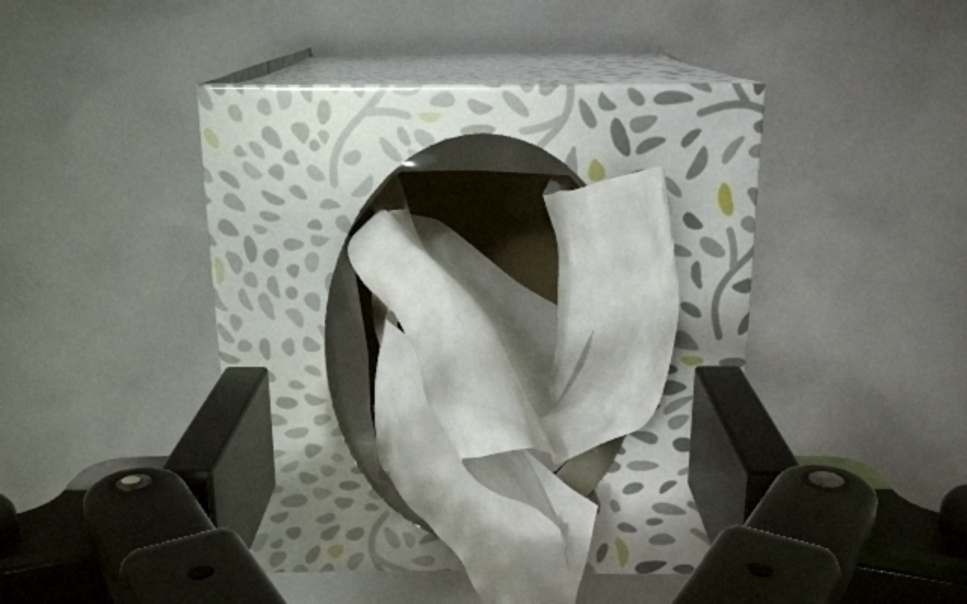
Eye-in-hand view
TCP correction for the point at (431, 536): 1.1 cm to the left, 4.8 cm down
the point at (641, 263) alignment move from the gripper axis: 3.1 cm to the right, 1.9 cm up
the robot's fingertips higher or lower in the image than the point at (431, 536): higher
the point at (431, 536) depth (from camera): 23.0 cm
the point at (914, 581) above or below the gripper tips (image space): below
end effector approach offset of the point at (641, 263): 2.9 cm
